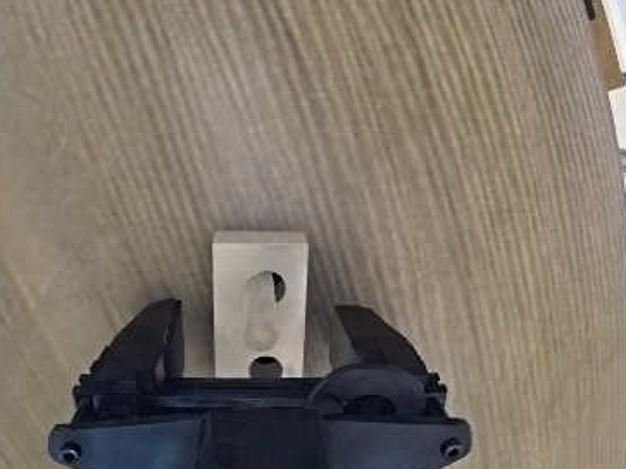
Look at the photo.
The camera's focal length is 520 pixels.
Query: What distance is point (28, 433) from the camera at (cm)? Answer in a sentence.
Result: That's 18.3cm.
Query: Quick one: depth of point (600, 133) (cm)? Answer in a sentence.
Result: Its depth is about 17.5cm.
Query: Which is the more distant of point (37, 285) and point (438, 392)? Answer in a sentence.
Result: I think point (37, 285).
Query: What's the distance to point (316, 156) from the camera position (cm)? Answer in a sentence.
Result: It's roughly 16.6cm from the lens.
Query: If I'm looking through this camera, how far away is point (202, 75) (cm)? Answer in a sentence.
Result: I'd estimate 15.5cm.
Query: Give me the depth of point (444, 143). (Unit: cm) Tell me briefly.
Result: Around 17.0cm.
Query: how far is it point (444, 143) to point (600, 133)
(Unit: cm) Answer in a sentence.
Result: They're about 6.7cm apart.
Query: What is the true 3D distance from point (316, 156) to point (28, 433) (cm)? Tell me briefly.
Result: About 16.3cm apart.
